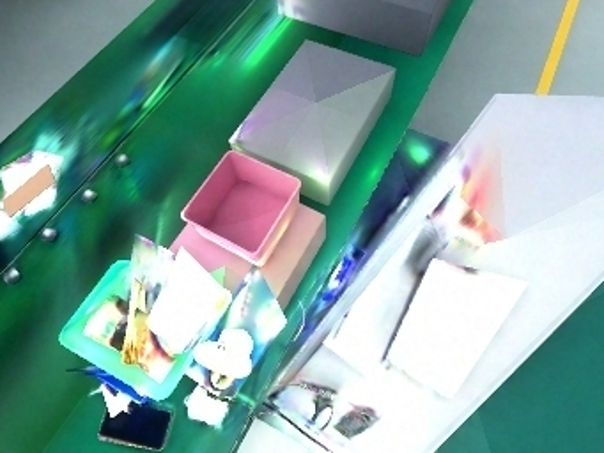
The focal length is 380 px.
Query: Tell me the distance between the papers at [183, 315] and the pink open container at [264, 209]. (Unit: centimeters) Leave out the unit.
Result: 31.7
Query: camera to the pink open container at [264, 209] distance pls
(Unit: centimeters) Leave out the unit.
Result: 97.9
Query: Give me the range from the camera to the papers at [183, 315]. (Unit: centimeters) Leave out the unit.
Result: 85.6
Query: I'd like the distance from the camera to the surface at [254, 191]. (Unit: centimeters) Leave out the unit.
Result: 100.2
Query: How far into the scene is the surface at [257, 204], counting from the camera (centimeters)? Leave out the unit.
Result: 98.6
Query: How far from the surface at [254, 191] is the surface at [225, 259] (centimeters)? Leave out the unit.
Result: 19.3
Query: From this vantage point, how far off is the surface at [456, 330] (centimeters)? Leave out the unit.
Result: 98.1
